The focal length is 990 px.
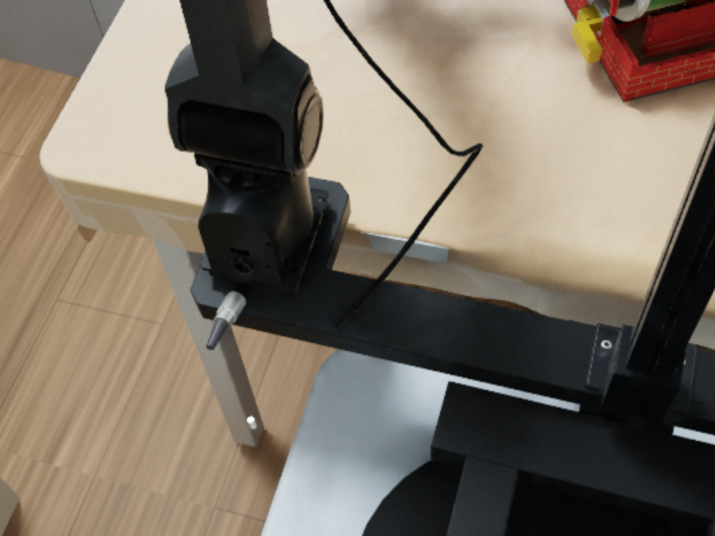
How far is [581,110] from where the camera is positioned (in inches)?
36.39

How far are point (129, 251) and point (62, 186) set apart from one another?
2.832 ft

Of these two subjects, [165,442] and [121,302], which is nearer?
[165,442]

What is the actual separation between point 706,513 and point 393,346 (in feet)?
0.83

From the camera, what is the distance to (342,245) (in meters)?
0.89

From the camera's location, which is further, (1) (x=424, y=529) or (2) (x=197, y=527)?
(2) (x=197, y=527)

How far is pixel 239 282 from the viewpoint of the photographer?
0.79 m

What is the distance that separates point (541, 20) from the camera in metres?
0.99

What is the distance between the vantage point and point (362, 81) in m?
0.96

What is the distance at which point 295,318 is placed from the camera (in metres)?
0.77

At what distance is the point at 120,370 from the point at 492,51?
3.079 ft

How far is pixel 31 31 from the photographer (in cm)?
193.5

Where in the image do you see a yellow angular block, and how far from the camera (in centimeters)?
(585, 46), 90.7 centimeters

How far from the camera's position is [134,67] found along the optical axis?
0.99m

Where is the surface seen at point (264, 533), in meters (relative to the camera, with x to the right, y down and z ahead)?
(-0.078, 0.223, 0.834)

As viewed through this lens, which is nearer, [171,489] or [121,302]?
[171,489]

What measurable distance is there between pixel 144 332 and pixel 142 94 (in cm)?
78.6

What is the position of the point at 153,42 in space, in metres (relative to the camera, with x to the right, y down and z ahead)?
(-0.206, -0.228, 1.005)
